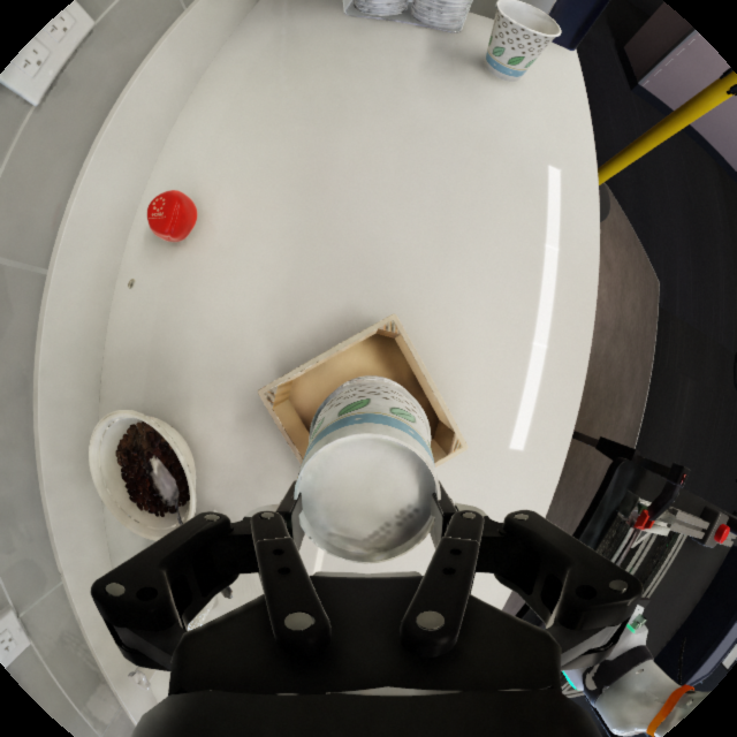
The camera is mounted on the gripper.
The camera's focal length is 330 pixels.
When pixel (547, 584) and the single paper cup at (515, 51) are compared by camera distance, the farther is the single paper cup at (515, 51).
Of pixel (464, 453) and pixel (662, 271), the shallower in depth is pixel (464, 453).
Checking pixel (644, 304) against pixel (156, 127), the one with less depth is pixel (156, 127).
The depth of the coffee beans at (133, 481) is 30.0 cm.
The scene depth at the white bowl at (119, 424) is 29.3 cm.
